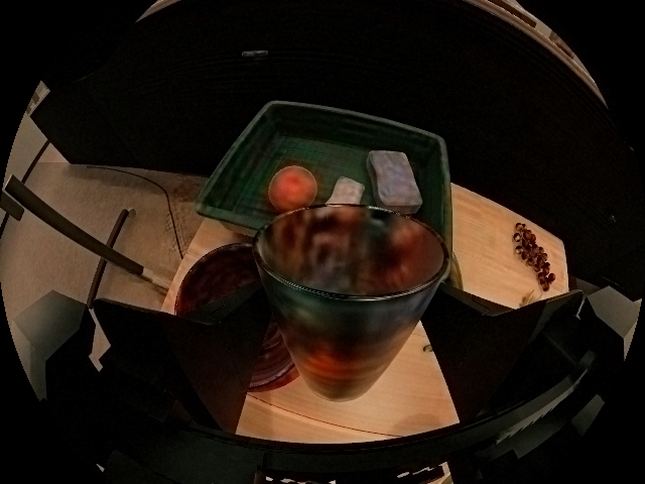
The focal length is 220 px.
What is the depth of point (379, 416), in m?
0.224
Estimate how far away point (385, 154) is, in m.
0.350
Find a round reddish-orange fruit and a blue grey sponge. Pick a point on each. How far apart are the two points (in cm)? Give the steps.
Round reddish-orange fruit: pixel (290, 197), depth: about 27.8 cm
Blue grey sponge: pixel (392, 169), depth: about 33.6 cm
Gap across the image: about 16.4 cm
Depth gap = 33.6 - 27.8 = 5.8 cm
Total distance = sqrt(gap across the image^2 + depth gap^2) = sqrt(16.4^2 + 5.8^2) = 17.4 cm
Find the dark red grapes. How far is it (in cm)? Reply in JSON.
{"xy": [533, 254], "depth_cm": 28.6}
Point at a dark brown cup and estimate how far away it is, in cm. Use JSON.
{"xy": [380, 287], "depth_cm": 12.4}
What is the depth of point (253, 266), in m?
0.250
